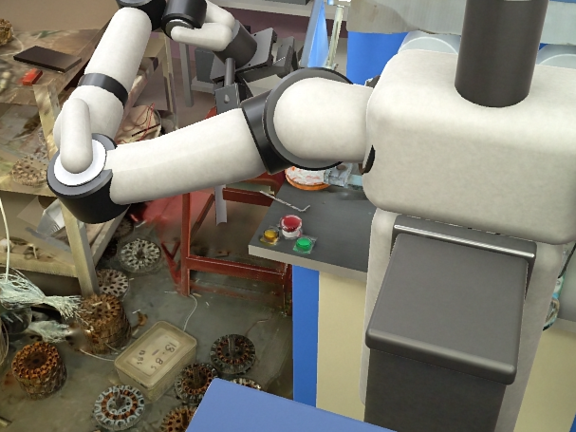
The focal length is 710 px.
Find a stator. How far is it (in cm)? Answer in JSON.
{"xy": [114, 400], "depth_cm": 192.7}
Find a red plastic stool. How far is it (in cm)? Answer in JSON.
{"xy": [222, 193], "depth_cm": 248.0}
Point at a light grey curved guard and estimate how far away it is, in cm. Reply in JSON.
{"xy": [441, 9], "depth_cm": 129.5}
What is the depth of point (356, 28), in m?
1.353
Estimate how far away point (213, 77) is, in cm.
104.1
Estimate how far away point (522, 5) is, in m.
0.521
